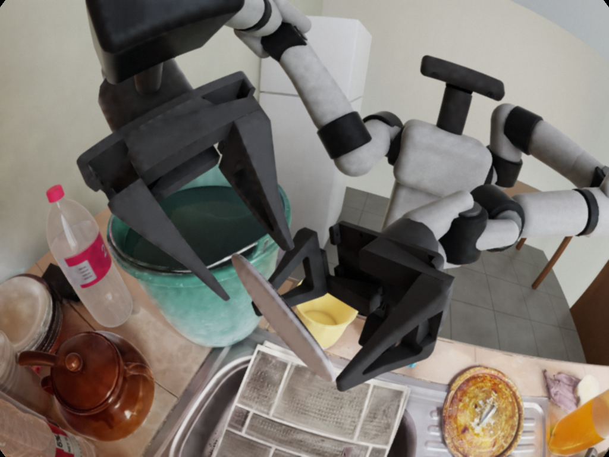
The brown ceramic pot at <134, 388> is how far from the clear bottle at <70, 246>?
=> approx. 250 mm
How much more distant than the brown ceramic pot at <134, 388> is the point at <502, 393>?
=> approx. 89 mm
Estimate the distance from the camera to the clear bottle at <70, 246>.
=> approx. 302 mm
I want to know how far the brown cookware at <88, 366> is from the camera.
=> approx. 254 mm
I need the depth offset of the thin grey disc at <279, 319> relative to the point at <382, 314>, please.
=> approx. -119 mm
